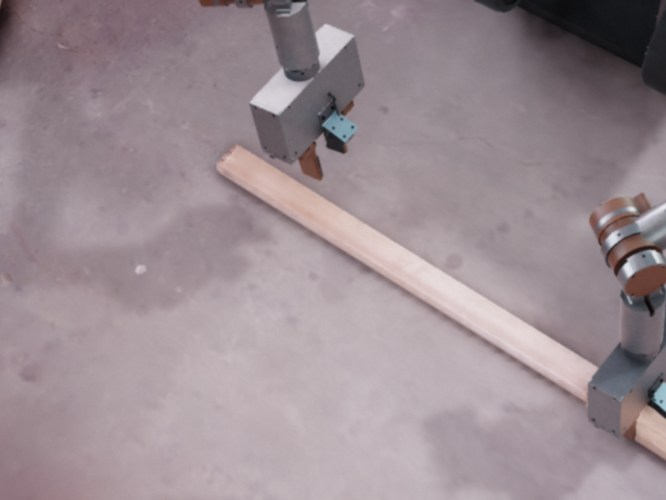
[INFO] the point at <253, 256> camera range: 8.5 feet
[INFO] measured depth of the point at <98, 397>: 8.2 feet
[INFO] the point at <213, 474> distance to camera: 8.0 feet
